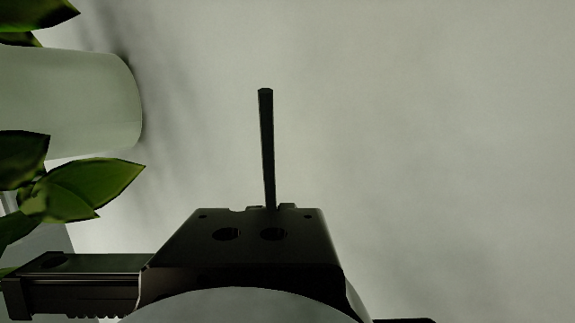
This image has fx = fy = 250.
the point at 365,74 camera range: 146mm
farther item, the point at 515,73 vs the point at 17,157: the point at 17,157
the point at 365,74 / the point at 518,32 distance: 66mm
the point at 379,50 distance to camera: 139mm
true distance the point at 446,19 to the point at 17,157: 314mm
range to the point at 446,19: 118mm
